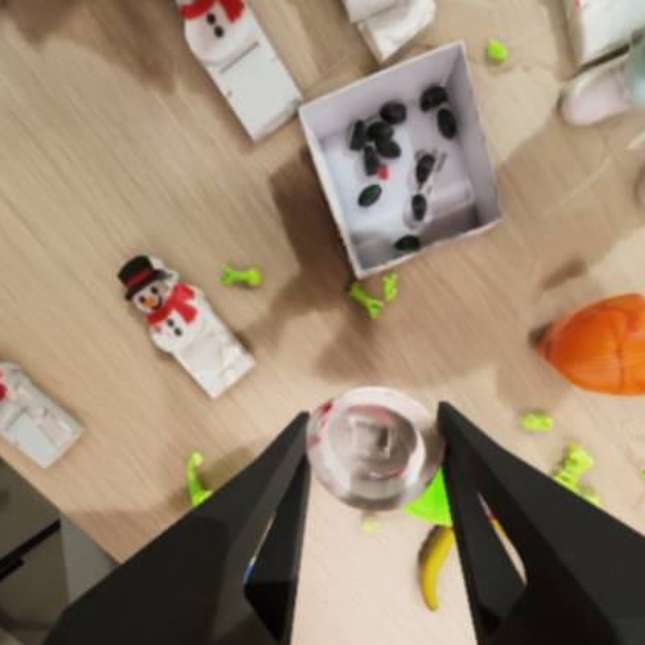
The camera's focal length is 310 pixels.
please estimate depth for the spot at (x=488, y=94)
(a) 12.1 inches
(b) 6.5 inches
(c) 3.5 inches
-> b
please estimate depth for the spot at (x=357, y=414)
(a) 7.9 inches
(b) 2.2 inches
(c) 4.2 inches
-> c
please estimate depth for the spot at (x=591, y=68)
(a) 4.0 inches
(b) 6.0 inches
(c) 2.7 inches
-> b
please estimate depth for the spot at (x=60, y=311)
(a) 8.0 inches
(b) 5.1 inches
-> a
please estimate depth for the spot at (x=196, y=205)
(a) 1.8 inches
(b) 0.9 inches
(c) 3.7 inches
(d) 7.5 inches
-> d
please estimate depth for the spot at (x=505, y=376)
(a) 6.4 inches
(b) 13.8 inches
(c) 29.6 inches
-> a
